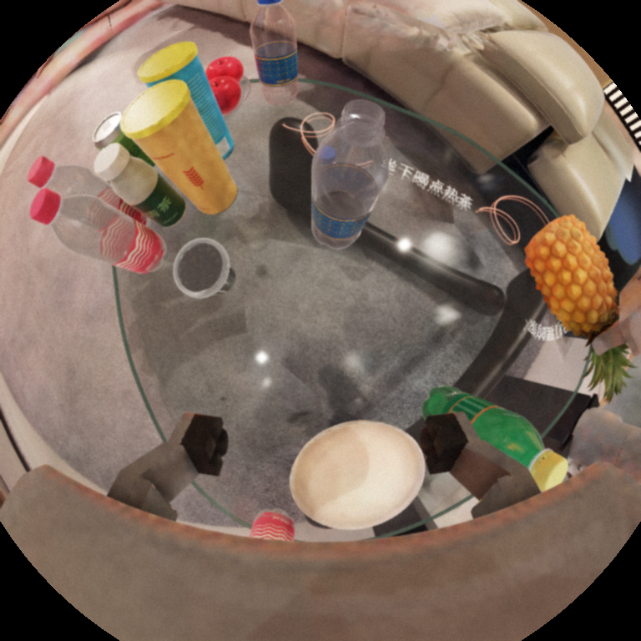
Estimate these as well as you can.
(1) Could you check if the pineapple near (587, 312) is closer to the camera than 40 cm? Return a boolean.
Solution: True
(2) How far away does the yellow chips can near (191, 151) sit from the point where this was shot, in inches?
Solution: ~7.8 in
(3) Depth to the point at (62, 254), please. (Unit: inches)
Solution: ~27.3 in
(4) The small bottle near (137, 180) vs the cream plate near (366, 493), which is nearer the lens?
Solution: The small bottle
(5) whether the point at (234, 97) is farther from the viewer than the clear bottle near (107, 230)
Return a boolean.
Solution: True
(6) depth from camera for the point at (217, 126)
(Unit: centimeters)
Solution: ~26.7 cm
